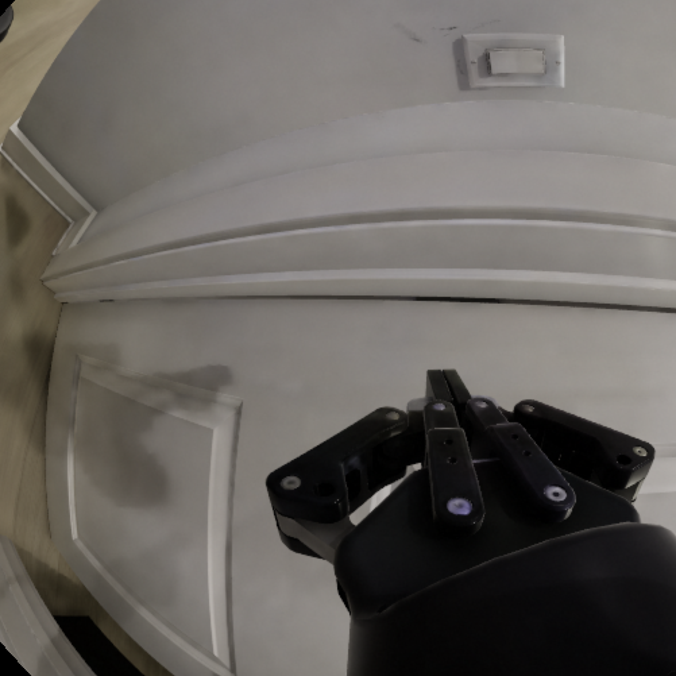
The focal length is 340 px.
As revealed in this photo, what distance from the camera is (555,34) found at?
0.19 metres

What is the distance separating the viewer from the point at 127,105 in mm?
412

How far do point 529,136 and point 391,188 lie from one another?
0.539 ft

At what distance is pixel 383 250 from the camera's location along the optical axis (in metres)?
0.29

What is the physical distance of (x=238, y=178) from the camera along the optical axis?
0.42m

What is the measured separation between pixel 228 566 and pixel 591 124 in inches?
27.88

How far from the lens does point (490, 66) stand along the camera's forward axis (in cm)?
25.9

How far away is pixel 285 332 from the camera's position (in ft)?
1.27

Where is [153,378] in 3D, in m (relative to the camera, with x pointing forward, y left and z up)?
(0.491, 0.303, -0.067)

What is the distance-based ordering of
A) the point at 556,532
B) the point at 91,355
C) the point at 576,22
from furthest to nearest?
the point at 91,355 > the point at 576,22 > the point at 556,532

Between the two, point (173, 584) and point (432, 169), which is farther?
point (173, 584)

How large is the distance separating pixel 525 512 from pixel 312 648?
418mm

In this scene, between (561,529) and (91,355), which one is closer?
(561,529)

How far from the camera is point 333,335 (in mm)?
360

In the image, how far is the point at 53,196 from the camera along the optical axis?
0.67 m

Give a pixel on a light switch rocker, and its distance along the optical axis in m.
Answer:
(501, 58), 0.244 m

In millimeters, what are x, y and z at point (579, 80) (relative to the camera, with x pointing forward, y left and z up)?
(229, -267, 298)

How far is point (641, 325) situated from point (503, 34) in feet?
1.11
